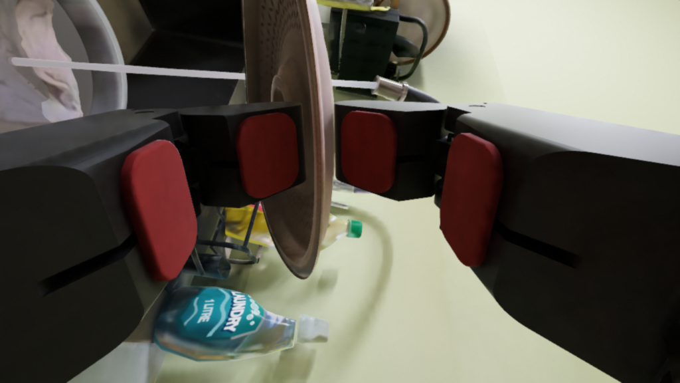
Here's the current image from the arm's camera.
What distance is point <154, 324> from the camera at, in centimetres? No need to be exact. 41 cm
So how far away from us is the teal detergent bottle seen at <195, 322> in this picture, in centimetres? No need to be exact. 41 cm
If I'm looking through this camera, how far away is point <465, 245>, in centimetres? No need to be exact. 8 cm
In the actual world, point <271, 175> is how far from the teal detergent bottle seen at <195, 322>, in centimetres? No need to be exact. 40 cm
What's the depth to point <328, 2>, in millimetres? 595 mm
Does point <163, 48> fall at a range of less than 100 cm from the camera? yes
